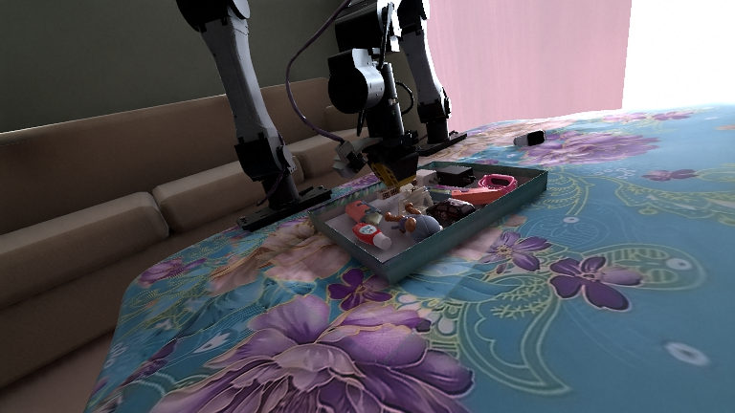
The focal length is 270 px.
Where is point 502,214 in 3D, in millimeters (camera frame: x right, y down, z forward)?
(179, 11, 356)

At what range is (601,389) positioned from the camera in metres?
0.149

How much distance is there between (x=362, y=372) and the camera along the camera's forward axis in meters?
0.195

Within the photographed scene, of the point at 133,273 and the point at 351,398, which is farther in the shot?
the point at 133,273

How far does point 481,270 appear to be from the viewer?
0.900 feet

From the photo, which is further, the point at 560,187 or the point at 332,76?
the point at 560,187

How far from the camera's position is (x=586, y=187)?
37.7cm

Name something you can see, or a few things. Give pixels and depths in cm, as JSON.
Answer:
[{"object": "small red bottle", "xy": [366, 235], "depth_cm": 36.2}, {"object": "black charger plug", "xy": [460, 181], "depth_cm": 47.4}]

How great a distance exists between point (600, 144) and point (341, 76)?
0.530 meters

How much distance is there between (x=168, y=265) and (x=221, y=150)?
151.7 centimetres

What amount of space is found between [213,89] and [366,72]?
1988 millimetres

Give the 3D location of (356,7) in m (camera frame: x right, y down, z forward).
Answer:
(-0.015, -0.278, 0.376)

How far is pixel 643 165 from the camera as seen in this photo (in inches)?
15.38

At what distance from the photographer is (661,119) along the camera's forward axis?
1.871ft

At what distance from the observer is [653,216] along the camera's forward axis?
279mm

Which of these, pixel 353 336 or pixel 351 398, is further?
pixel 353 336

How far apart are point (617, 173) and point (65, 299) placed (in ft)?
5.071

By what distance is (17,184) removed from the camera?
4.082 feet
